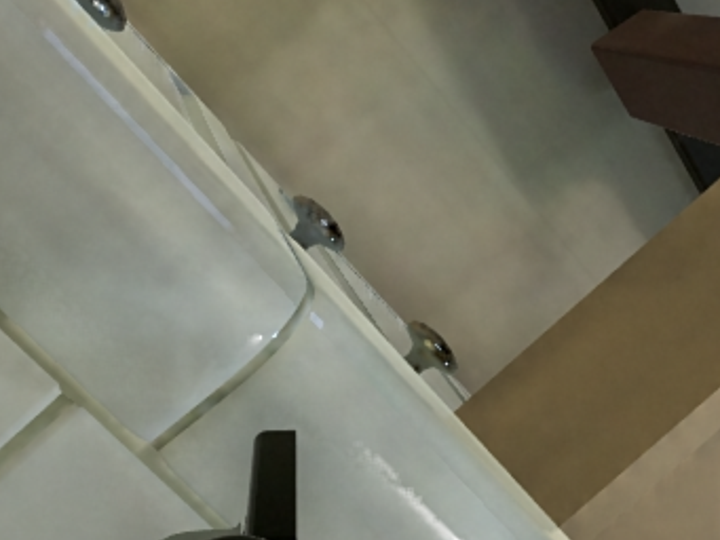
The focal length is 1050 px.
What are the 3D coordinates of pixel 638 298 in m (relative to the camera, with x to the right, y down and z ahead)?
(0.100, 0.010, 0.384)

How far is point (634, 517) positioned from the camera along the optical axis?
1.419 ft

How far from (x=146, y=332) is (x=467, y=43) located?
996mm

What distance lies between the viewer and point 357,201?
45.38 inches

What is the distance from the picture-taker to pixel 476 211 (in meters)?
1.19

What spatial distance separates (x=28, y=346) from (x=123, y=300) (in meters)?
0.02

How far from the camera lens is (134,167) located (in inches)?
6.78

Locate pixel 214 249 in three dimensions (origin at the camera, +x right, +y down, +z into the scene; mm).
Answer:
(-25, -3, 179)

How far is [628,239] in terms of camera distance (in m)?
1.23

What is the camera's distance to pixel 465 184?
1.17 metres

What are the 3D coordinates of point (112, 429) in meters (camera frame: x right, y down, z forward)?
(-0.044, 0.028, 0.185)

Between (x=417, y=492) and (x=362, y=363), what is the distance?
27 mm

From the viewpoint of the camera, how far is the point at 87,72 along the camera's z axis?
170 mm

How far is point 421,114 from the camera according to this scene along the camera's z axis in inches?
44.91

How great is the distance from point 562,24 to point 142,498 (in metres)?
1.04

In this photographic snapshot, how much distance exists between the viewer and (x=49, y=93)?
0.543 feet
